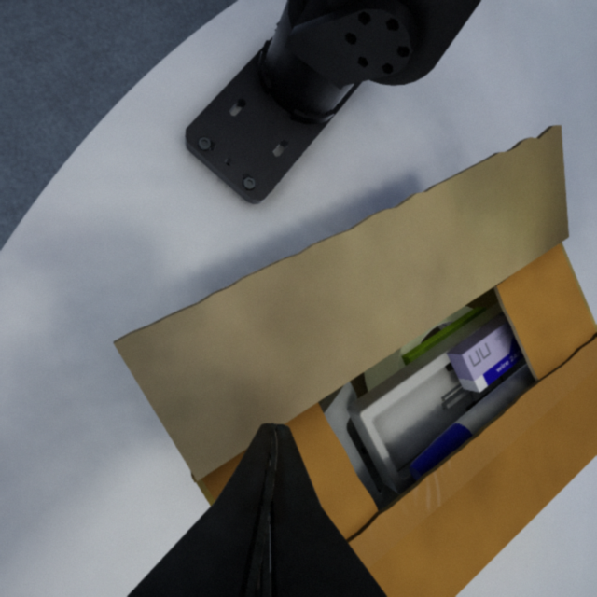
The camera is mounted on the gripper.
The small staple box at 503,348 sits 24.0 cm from the camera.
Along the camera's viewing axis, pixel 256,148 is 26.8 cm out.
Ranking pixel 360,298 and pixel 295,67 by depth, the farther comes out as pixel 295,67.
A string stretched from pixel 10,511 to the small staple box at 503,348 would measure 31.8 cm.
Pixel 244,202 sits 28.0 cm from the camera.
